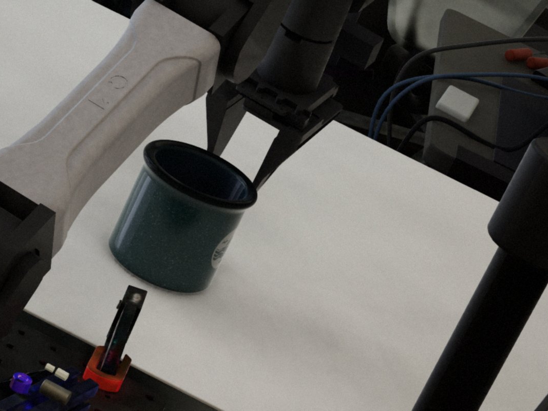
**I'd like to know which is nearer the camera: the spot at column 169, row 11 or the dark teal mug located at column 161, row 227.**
the spot at column 169, row 11

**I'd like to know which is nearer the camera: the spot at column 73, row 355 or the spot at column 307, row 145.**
the spot at column 73, row 355

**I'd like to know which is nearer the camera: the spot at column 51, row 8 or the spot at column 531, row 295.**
the spot at column 531, row 295

